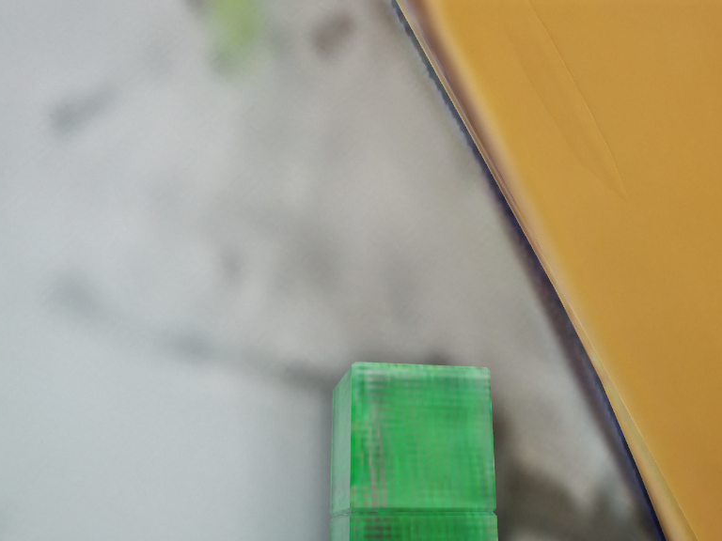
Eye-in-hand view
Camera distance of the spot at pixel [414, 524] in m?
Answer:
0.101 metres
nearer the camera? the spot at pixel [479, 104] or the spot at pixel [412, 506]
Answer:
the spot at pixel [412, 506]
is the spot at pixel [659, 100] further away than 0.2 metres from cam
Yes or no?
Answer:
no
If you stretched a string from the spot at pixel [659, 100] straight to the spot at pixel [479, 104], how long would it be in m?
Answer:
0.037 metres
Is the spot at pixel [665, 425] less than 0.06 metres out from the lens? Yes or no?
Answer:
no
